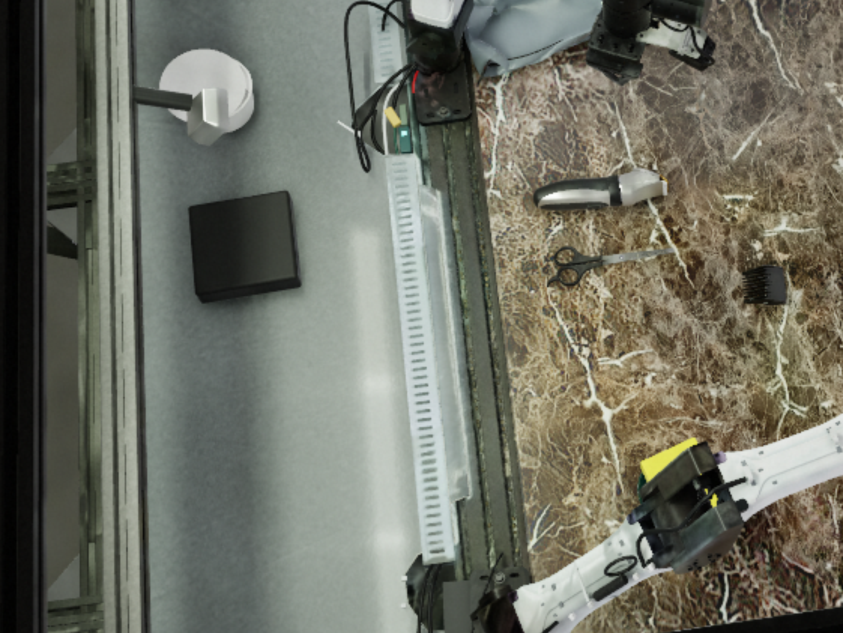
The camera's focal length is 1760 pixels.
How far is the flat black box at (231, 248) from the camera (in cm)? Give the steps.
Actual span ≈ 13.3 cm
Opposite edges: (192, 255), (297, 238)
Span in pixels = √((297 − 192)² + (255 − 238)²) = 106 px
Depth = focal length × actual span ÷ span in pixels = 1760 × 13.3 ÷ 106 = 220.8 cm
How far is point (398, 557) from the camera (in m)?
2.080
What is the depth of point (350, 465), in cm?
212.9
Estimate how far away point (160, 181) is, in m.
2.299
